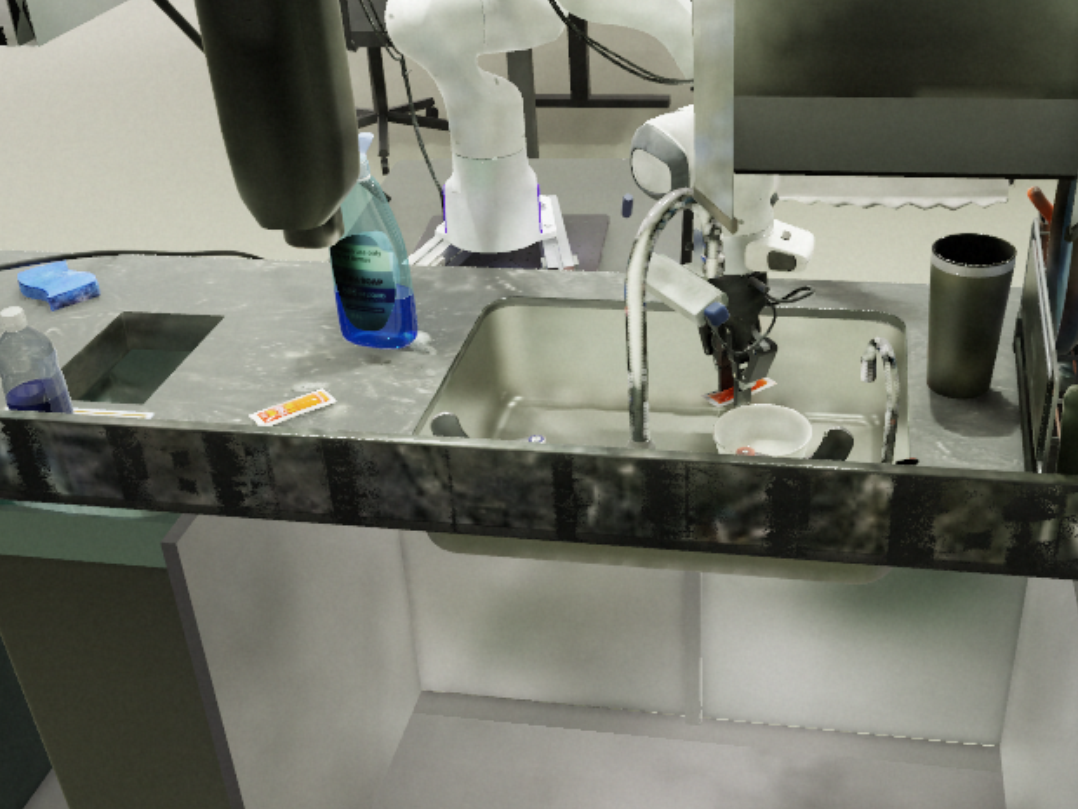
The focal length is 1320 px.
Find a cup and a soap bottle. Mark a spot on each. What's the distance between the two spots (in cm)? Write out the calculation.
Cup: pixel (976, 279), depth ≈ 135.9 cm
Soap bottle: pixel (32, 381), depth ≈ 133.8 cm
Difference across the image ≈ 96.7 cm
Depth difference = 135.9 − 133.8 = 2.1 cm
Straight-line distance = √(difference across the image² + depth difference²) = √(96.7² + 2.1²) = 96.7 cm
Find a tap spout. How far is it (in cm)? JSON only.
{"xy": [633, 324], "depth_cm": 119.2}
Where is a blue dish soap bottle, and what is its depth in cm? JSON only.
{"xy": [367, 280], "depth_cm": 156.6}
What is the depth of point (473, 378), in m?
1.671
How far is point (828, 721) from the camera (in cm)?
209.2
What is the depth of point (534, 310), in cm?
173.2
